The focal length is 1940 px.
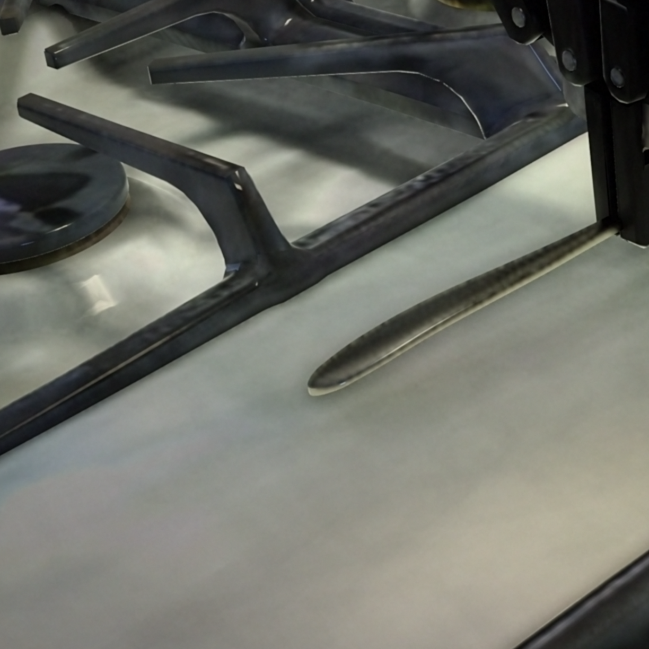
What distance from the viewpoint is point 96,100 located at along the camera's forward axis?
67.5cm

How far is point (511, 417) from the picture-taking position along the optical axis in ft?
1.355

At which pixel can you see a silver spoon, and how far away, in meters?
[423, 324], 0.426 meters

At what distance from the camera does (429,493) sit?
15.48 inches

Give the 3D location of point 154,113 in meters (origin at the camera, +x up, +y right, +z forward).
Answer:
(0.071, -0.058, 0.658)

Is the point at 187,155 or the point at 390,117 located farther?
the point at 390,117

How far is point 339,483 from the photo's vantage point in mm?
401

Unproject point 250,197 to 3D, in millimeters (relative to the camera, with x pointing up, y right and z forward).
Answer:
(31, -18, 472)

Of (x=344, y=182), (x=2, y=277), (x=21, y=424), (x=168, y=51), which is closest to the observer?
(x=21, y=424)

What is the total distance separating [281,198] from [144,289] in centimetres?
6.2

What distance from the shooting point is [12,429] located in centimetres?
43.3

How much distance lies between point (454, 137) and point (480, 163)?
0.329 ft

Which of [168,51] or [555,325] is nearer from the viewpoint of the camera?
[555,325]

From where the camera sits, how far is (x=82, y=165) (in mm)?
581

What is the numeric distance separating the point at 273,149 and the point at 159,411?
0.652 feet

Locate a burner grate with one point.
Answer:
(481, 86)

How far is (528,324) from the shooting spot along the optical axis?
1.461 ft

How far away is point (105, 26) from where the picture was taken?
22.66 inches
